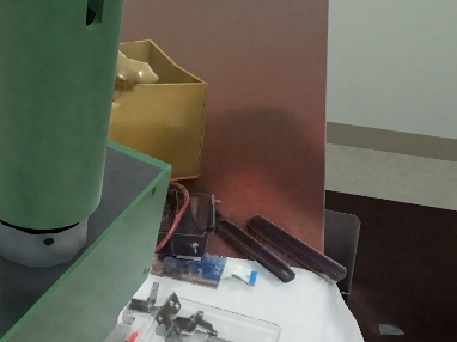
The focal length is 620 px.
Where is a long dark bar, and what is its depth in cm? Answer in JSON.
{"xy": [278, 240], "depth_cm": 52.3}
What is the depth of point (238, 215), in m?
0.570
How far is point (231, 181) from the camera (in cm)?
61.8
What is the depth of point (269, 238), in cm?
53.0
